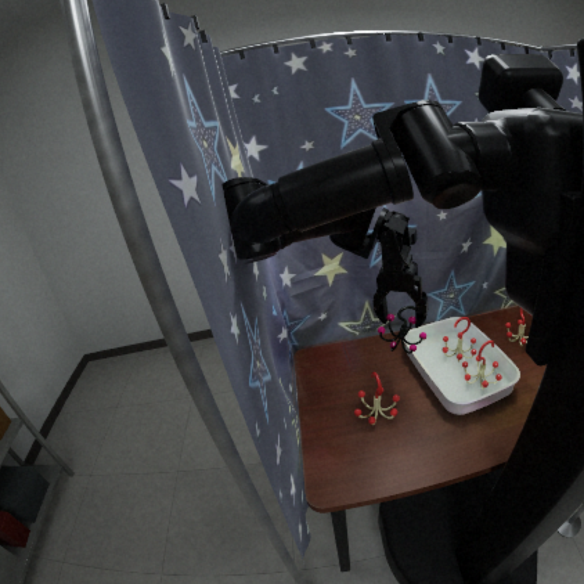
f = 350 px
[request] How far from the surface at <557, 300> is the surface at <541, 94>, in millimetres?
[reply] 323 mm
[request] Checking: how far is the surface at <154, 422> from my camera right now, in millimetres?
[reply] 1962 mm
[request] Estimate depth: the surface at <557, 300>. Use millimetres.
[reply] 385 mm
[request] Depth of the surface at <483, 449> from the viewer, in millimetres?
[reply] 689 mm
[request] Work out how far the surface at <555, 331> is from the surface at <154, 422>. Use millimetres.
[reply] 2152 mm
[request] camera to the surface at <541, 94> distance pls
Use millimetres.
[reply] 385 mm
[request] What distance separates the surface at <558, 316> from the surface at <483, 449>, in millimetres?
[reply] 461 mm
